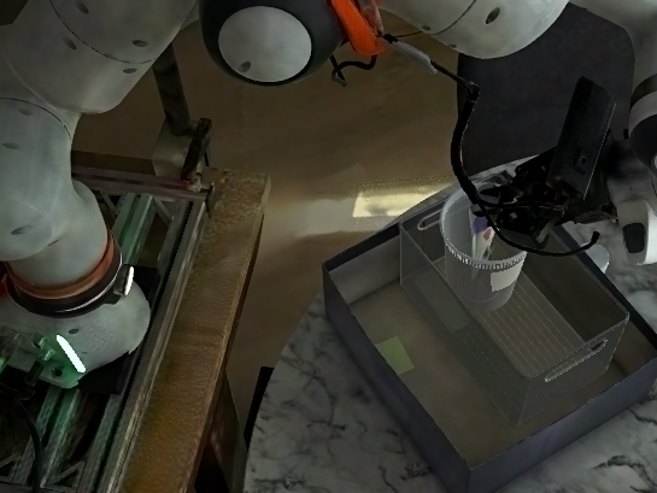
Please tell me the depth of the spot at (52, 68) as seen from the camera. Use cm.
81.0 cm
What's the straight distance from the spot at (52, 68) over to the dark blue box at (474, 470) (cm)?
55.9 cm
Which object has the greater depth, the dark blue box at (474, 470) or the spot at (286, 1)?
The dark blue box at (474, 470)
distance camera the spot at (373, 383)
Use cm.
116.7 cm
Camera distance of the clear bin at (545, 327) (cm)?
120.1 cm
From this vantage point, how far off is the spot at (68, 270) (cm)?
103.7 cm
